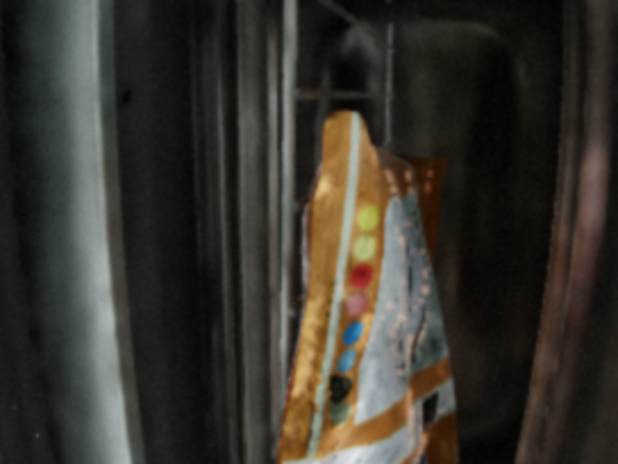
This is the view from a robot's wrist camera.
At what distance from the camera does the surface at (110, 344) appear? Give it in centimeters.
13 centimeters
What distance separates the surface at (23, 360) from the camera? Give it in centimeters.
13 centimeters
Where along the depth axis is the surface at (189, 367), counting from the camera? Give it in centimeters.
24 centimeters
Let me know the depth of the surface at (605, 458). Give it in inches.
7 inches
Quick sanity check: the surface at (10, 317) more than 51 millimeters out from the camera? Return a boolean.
True
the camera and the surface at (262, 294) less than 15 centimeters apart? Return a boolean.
False
